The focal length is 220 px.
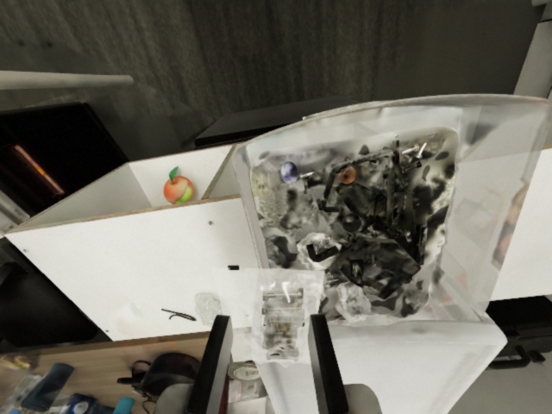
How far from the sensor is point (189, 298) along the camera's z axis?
0.399 m

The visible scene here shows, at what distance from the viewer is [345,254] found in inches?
6.63

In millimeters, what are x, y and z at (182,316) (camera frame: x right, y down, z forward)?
(-181, 211, 422)

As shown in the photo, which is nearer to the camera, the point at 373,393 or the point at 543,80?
the point at 373,393

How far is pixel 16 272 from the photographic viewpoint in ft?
3.141

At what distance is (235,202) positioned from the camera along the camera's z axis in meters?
0.295

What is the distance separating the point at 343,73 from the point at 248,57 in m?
0.395

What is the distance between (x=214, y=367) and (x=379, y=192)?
0.451 ft

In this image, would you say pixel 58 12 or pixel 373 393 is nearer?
pixel 373 393

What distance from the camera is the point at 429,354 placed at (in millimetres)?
164

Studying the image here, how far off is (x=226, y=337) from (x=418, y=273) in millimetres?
168

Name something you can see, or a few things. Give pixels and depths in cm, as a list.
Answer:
- dark blue cylinder [47, 384]: 62.3 cm

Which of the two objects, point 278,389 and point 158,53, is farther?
point 158,53

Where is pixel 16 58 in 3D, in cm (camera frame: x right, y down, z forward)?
(-103.9, -59.7, 87.3)

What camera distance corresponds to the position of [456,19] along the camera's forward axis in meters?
0.820

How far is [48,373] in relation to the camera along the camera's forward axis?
2.121ft

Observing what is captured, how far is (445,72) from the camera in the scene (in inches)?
35.75

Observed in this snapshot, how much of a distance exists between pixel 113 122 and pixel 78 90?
0.160 metres
